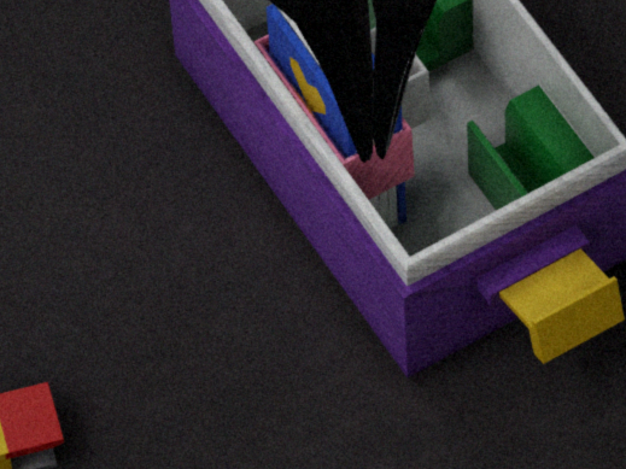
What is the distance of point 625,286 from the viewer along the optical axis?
1954 mm

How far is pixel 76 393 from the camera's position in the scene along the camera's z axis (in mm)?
1938

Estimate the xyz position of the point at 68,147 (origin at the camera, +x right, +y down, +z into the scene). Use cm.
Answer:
(-9.6, -3.4, 199.8)

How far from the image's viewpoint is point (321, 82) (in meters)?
1.90

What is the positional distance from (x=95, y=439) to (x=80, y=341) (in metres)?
0.04

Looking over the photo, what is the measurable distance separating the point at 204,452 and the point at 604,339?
15.9 centimetres

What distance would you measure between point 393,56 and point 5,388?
273 mm

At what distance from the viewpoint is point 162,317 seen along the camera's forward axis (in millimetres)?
1955

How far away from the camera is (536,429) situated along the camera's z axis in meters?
1.92

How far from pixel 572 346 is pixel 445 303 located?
0.05 metres

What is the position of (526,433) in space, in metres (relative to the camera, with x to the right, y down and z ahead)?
(0.080, 0.075, 1.921)

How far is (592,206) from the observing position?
1.91 metres

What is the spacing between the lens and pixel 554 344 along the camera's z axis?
1893 mm

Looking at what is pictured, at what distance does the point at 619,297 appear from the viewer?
1.90 metres
